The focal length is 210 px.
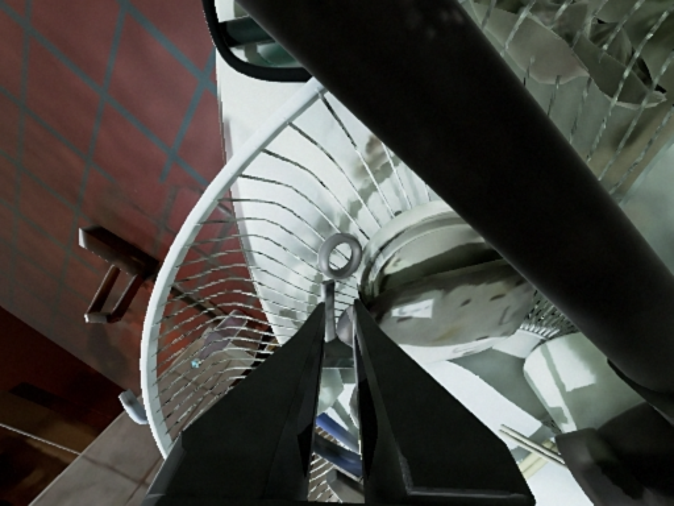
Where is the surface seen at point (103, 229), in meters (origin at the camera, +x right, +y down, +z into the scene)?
(-1.236, -0.122, 1.104)

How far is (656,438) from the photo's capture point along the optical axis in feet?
0.242

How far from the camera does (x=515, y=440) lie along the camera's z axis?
0.317 ft

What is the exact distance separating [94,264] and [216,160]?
3.672 ft

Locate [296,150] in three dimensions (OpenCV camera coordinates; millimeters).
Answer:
(-25, -63, 128)

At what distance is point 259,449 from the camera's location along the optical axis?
0.119 feet

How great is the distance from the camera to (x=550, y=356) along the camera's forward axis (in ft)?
0.434

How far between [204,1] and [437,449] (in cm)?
17.9

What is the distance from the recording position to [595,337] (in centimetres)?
5.6

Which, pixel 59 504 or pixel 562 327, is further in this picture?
pixel 59 504

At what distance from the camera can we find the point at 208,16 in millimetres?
99

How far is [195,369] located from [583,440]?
1.227 meters

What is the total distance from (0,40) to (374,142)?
173.2cm

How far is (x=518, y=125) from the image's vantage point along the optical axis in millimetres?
34

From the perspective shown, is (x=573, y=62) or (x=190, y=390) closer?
(x=573, y=62)

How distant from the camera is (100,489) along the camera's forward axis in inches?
24.06

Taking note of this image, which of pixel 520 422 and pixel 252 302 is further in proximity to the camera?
pixel 252 302
